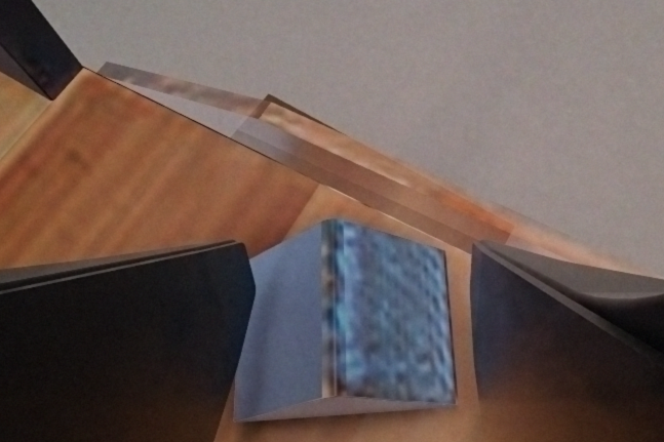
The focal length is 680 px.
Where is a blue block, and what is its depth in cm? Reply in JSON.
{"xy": [346, 318], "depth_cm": 10.9}
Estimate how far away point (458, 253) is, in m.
0.13
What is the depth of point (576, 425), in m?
0.04
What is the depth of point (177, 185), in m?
0.14
